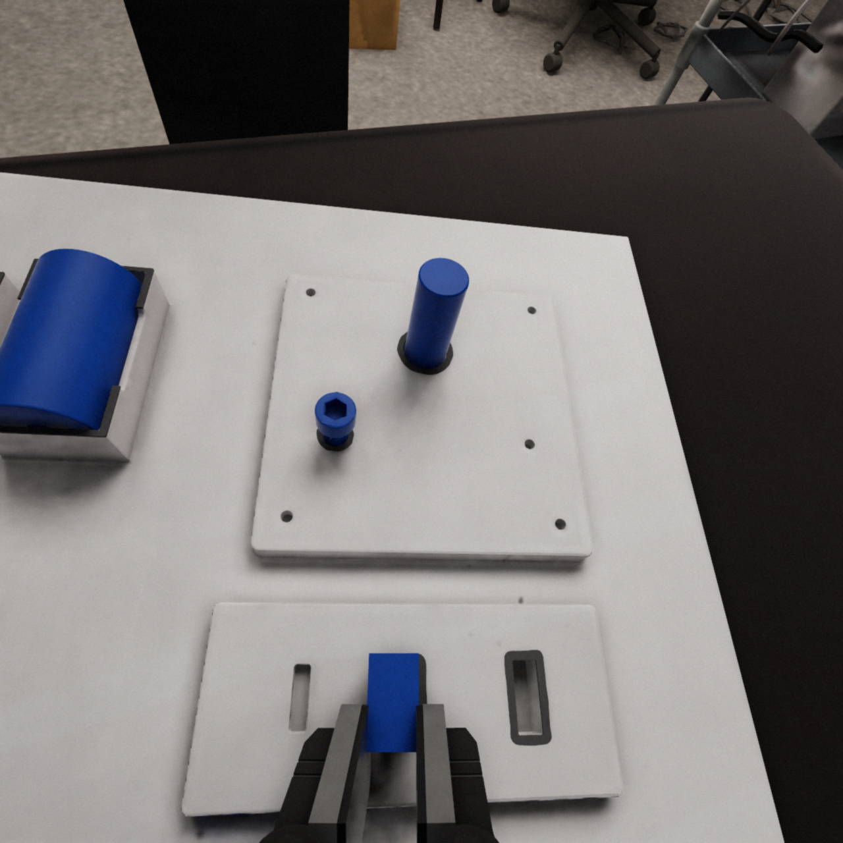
Prompt: Along the gripper's forward direction, how far do the fingertips have left to the blue peg at pixel (440, 315)? No need to be exact.
Response: Roughly 5 centimetres.

Prompt: How far is the small blue fastener at pixel (339, 423) from the end of the gripper fingers? No need to be exact.
Response: 9 centimetres.

Prompt: To get the blue peg at pixel (440, 315) straight ahead of the gripper, up or down in its camera view?
Response: Go up.

Prompt: Is the blue peg at pixel (440, 315) left or right of the robot hand?
Response: For the blue peg at pixel (440, 315), it's right.

